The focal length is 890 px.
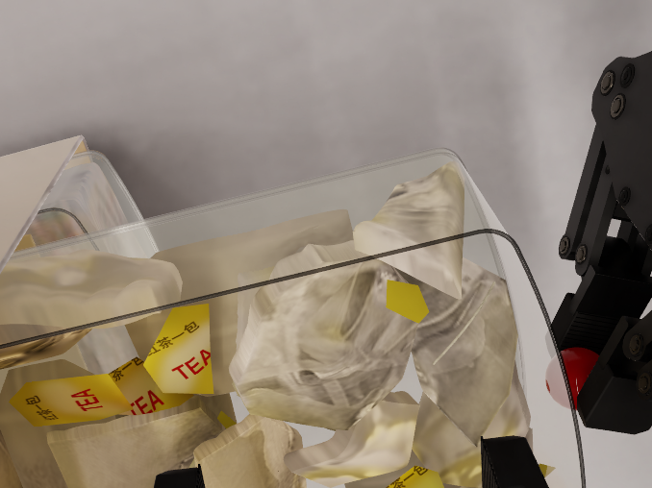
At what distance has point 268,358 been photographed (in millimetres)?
215

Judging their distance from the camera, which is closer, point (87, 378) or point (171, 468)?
point (87, 378)

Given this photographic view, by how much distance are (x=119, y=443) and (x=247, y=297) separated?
2.11 inches

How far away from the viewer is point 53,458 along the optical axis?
0.826 feet

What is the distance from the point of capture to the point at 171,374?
22.6 cm

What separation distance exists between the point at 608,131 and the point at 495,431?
8.8cm

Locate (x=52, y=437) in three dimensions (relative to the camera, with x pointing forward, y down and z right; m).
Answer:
(0.244, 0.053, -0.075)

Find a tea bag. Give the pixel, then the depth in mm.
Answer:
[102, 393], 220 mm

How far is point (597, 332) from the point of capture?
23.5 cm

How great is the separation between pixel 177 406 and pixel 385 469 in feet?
0.20

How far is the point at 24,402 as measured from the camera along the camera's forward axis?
0.710 feet

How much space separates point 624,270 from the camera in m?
0.23

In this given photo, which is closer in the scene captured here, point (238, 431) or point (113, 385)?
point (113, 385)

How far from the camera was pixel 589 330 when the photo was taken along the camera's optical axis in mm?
234

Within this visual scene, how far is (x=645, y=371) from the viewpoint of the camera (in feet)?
0.65

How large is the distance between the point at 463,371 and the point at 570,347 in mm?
29

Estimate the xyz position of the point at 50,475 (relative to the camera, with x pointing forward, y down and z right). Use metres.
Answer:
(0.254, 0.066, -0.079)
